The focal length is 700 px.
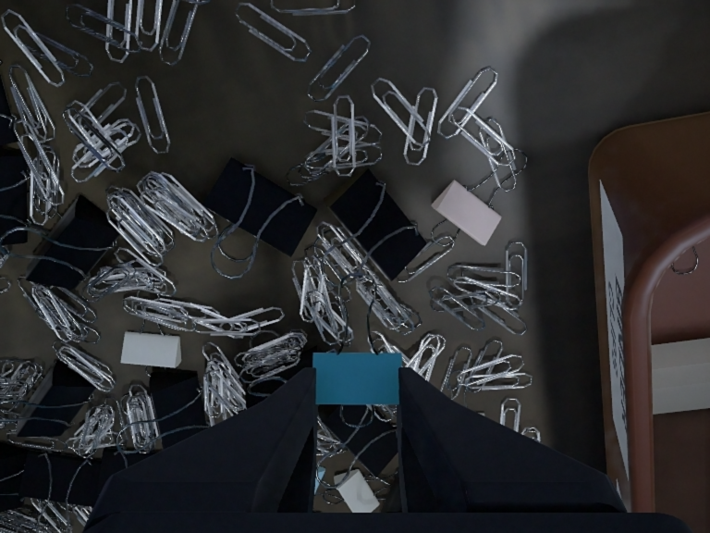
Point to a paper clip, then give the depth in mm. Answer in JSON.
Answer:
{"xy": [523, 268], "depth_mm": 233}

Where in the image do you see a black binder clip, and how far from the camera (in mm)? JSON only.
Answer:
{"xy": [276, 207], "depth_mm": 224}

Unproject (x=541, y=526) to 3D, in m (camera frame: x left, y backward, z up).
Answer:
(-0.021, -0.079, -0.029)

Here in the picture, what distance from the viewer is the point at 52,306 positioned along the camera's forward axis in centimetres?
25.4

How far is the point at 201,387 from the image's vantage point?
0.875 feet

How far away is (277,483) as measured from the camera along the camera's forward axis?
0.100 m

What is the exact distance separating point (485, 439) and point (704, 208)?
2.57 inches

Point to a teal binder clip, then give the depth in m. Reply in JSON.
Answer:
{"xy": [336, 370], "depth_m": 0.157}

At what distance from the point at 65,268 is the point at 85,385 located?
52mm

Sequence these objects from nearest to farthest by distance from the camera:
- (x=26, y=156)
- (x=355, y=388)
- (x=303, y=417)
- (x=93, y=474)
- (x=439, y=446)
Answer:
(x=439, y=446) < (x=303, y=417) < (x=355, y=388) < (x=26, y=156) < (x=93, y=474)

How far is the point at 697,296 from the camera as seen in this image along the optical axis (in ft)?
0.762

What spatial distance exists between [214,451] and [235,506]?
17 mm

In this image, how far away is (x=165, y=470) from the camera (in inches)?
3.49

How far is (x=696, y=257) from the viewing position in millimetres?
224

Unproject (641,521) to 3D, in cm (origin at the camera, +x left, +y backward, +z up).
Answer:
(-3.2, -7.9, -2.9)

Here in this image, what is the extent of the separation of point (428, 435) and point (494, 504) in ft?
0.094

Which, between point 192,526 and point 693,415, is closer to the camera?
point 192,526

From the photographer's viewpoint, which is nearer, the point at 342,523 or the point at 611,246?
the point at 342,523

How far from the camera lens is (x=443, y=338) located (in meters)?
0.247

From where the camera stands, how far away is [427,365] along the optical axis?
25.0 centimetres
